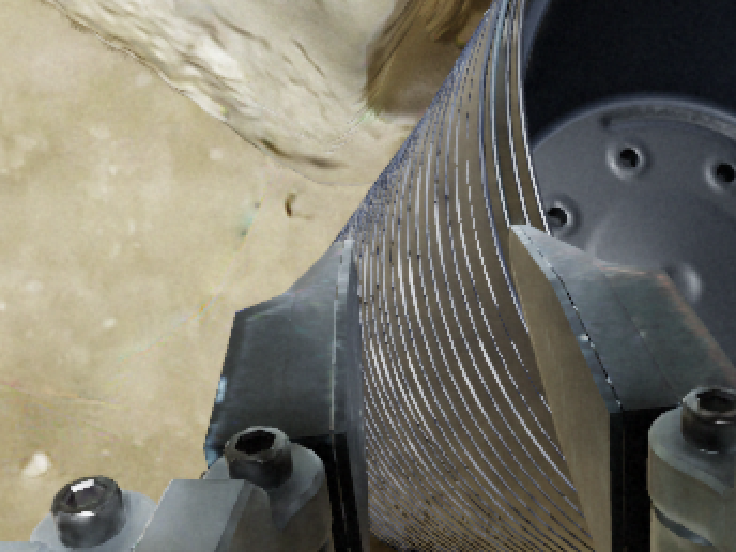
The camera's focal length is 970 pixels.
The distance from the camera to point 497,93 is 21.1 cm.
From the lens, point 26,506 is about 62.4 cm away.
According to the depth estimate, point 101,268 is 66.4 cm from the camera.
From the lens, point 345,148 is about 69.9 cm away.
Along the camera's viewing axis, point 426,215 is 27.2 cm out.
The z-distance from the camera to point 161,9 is 63.2 cm.
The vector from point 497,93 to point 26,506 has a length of 51.6 cm.
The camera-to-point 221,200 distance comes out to 69.6 cm.
